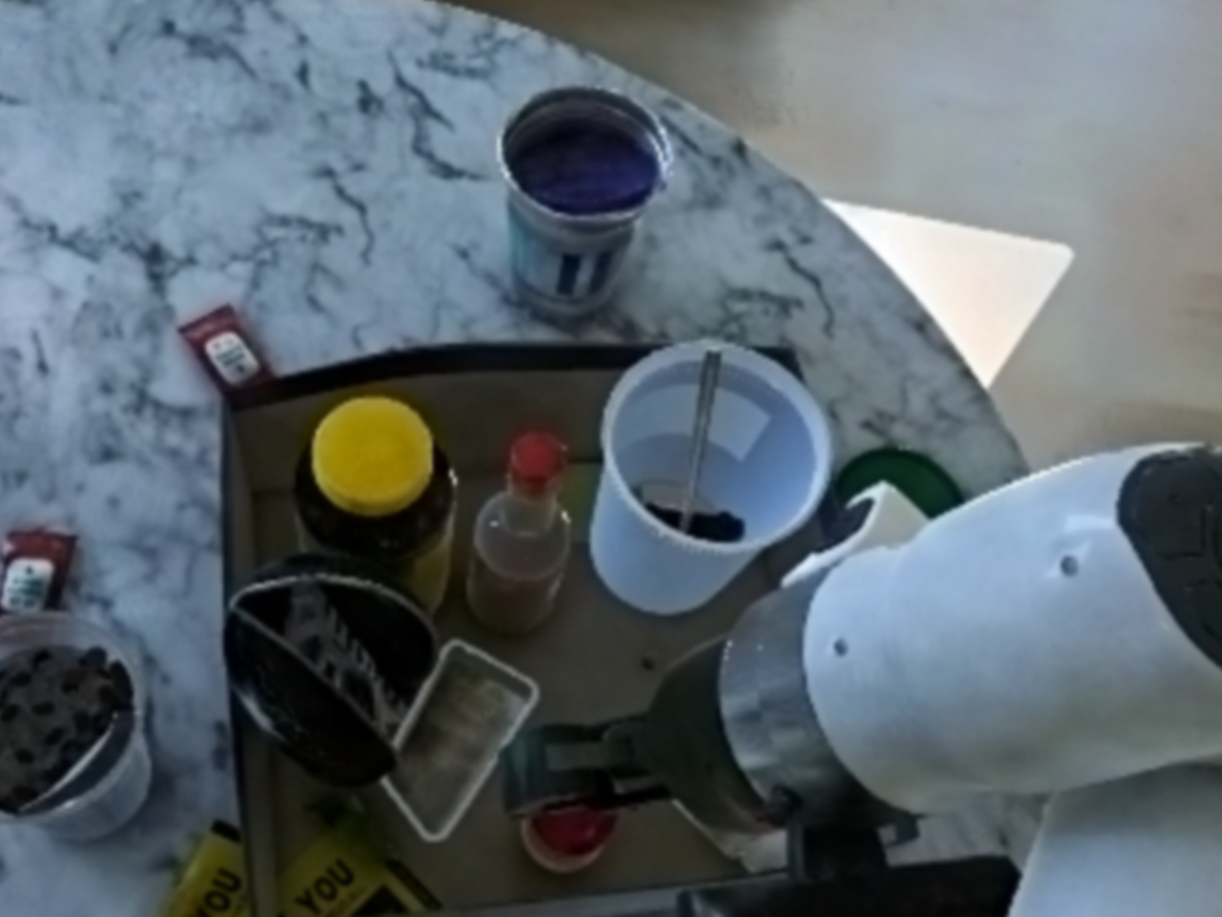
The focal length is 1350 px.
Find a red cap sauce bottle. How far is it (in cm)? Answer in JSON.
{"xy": [506, 578], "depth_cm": 68.6}
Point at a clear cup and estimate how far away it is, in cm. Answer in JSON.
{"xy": [114, 750], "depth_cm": 59.3}
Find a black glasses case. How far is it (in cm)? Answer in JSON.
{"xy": [362, 753], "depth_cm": 61.3}
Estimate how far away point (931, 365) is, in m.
0.88
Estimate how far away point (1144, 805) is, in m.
0.37
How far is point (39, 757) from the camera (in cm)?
61.9
